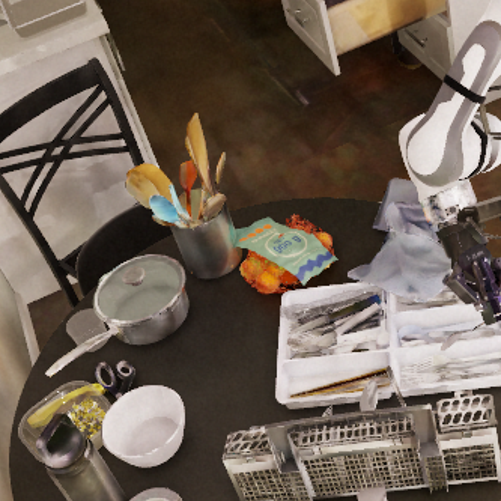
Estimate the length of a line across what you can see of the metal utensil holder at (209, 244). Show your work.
Actual size ≈ 19.5 cm
Opposite edges: (191, 194), (219, 276)
Apparent size = √((219 - 191)² + (276 - 194)²) = 87 px
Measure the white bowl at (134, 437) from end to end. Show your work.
Actual size ≈ 16.3 cm
Opposite edges: (126, 461), (164, 386)
Apparent size = √((164 - 126)² + (461 - 386)²) = 84 px
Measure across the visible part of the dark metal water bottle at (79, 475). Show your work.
Actual size ≈ 8.5 cm
Opposite edges: (60, 489), (103, 459)
Apparent size = √((103 - 60)² + (489 - 459)²) = 52 px
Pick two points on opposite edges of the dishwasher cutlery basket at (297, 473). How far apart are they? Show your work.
Actual size ≈ 44.7 cm
Opposite edges: (231, 479), (496, 433)
Apparent size = √((496 - 231)² + (479 - 433)²) = 269 px
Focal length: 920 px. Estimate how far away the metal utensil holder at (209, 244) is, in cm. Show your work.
Depth = focal length · actual size / apparent size = 920 · 19.5 / 87 = 206.2 cm
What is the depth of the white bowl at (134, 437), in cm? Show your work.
Depth = focal length · actual size / apparent size = 920 · 16.3 / 84 = 178.5 cm
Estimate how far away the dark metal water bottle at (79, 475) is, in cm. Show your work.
Depth = focal length · actual size / apparent size = 920 · 8.5 / 52 = 150.4 cm
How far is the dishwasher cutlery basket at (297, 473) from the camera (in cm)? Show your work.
Depth = focal length · actual size / apparent size = 920 · 44.7 / 269 = 152.9 cm
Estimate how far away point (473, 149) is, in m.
1.387
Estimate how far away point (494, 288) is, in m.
1.512
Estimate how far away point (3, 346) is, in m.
2.634
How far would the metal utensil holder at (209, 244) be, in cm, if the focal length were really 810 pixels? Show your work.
Depth = focal length · actual size / apparent size = 810 · 19.5 / 87 = 181.6 cm
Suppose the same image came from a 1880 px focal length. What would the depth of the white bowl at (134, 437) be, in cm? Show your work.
Depth = focal length · actual size / apparent size = 1880 · 16.3 / 84 = 364.8 cm
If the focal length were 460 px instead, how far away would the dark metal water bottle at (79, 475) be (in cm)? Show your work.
Depth = focal length · actual size / apparent size = 460 · 8.5 / 52 = 75.2 cm
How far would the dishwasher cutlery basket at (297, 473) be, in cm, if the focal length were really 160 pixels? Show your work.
Depth = focal length · actual size / apparent size = 160 · 44.7 / 269 = 26.6 cm
